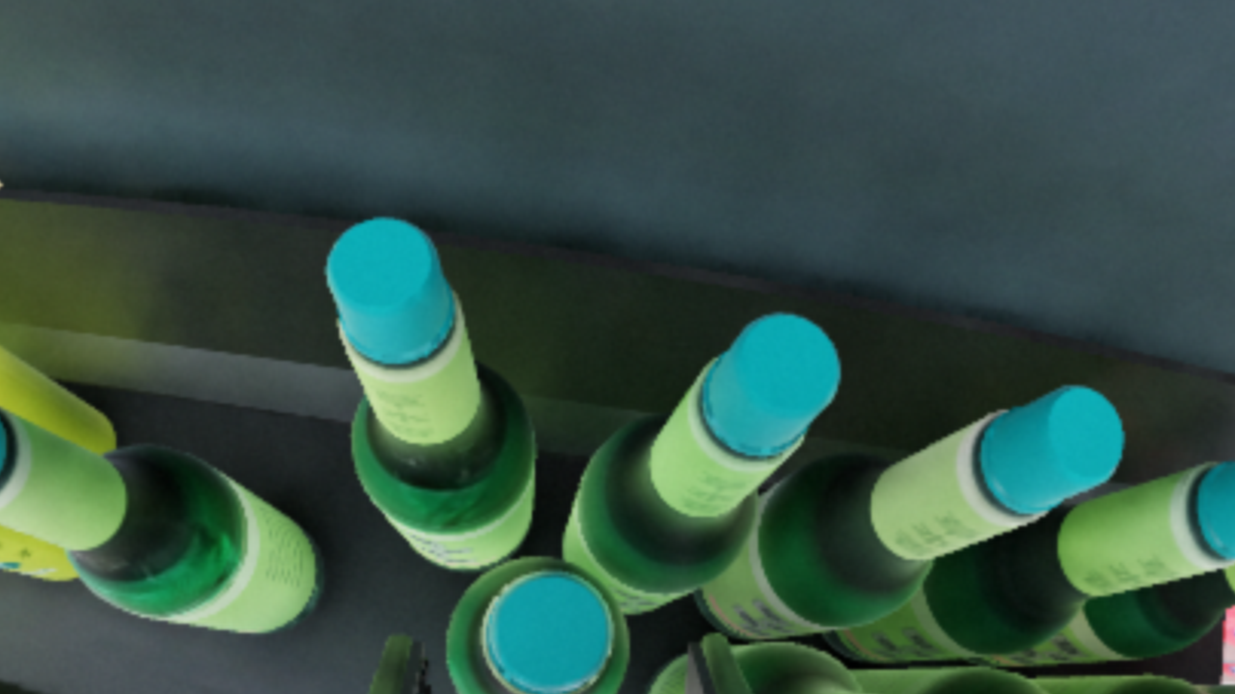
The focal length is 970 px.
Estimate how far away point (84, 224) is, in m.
0.23
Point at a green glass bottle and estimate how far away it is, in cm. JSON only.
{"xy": [863, 527], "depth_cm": 21.3}
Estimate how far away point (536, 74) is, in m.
0.17
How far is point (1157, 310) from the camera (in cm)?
19.3
